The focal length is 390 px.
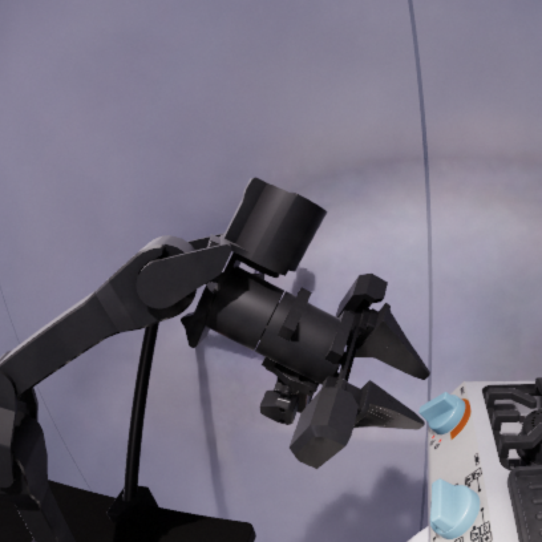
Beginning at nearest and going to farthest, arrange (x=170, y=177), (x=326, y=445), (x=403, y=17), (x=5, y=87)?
1. (x=326, y=445)
2. (x=403, y=17)
3. (x=170, y=177)
4. (x=5, y=87)

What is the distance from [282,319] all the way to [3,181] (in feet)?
5.35

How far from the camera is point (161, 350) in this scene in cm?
126.6

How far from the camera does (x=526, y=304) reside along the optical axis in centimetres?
78.4

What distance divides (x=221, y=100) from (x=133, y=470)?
34.04 inches

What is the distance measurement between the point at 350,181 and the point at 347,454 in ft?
2.65

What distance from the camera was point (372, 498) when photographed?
3.666ft

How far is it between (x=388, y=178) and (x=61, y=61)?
3.765ft

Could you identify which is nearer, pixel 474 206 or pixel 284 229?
pixel 284 229

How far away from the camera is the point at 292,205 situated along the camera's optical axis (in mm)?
291

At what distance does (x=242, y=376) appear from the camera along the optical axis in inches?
45.86

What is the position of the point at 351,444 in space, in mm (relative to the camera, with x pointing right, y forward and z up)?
(237, 1085, -521)

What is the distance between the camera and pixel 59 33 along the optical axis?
3.579 feet

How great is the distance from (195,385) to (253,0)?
115.0 cm

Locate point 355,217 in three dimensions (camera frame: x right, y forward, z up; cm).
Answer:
(19.2, 90.3, 12.9)

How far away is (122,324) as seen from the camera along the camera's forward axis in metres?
0.29

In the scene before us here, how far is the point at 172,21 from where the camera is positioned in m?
0.94

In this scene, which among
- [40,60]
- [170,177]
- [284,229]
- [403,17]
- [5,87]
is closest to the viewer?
[284,229]

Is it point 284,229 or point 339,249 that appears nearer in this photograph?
point 284,229

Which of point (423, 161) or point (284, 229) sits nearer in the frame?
point (284, 229)

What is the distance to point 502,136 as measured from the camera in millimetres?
721

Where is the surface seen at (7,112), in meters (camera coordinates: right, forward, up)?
(-1.062, 1.278, 0.691)

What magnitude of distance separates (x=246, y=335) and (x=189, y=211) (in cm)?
82.5
